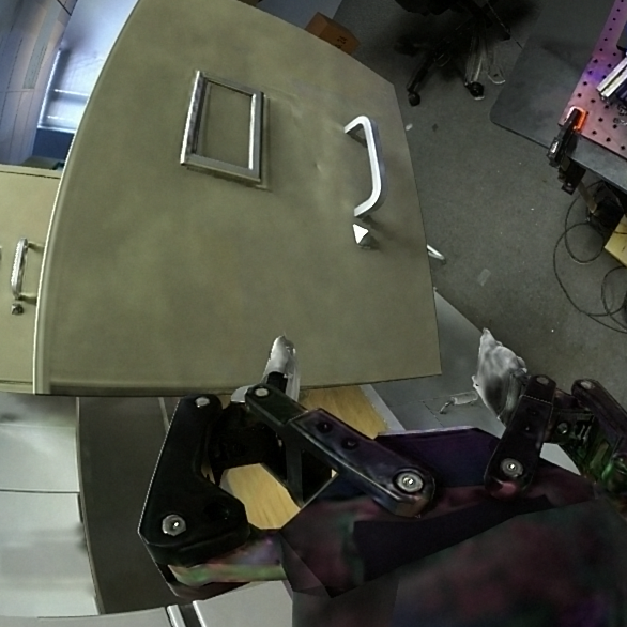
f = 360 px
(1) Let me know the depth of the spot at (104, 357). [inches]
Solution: 5.9 in.
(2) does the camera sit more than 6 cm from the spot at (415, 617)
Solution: No.
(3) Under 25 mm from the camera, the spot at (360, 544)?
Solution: No.
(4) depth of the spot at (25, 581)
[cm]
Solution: 47.6 cm.
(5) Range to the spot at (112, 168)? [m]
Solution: 0.164 m.
